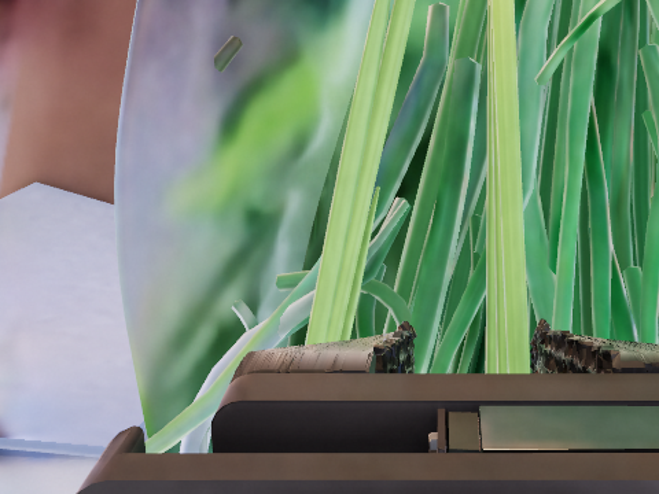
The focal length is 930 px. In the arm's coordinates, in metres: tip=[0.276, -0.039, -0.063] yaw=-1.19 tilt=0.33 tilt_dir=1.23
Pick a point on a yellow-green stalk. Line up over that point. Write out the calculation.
Yellow-green stalk: pixel (501, 58)
Going straight down, the gripper lands at: (494, 339)
Offset right in the image: about 0.002 m
Offset up in the image: about 0.069 m
Image right, in the arm's axes = (cos(yaw), sin(yaw)) = (cos(-1.19), sin(-1.19)) = (0.372, -0.928)
Image up, in the arm's axes = (-sin(yaw), cos(yaw)) = (0.928, 0.372)
Move = offset right * image right + offset up * image up = 0.002 * (0.372, -0.928) + 0.069 * (0.928, 0.372) = (0.065, 0.024) m
Goal = tip + move = (0.276, -0.039) + (0.065, 0.024) = (0.341, -0.015) m
Distance to move = sqrt(0.065^2 + 0.024^2) = 0.069 m
Lined up before moving (within 0.02 m)? 0.069 >= 0.02, so no
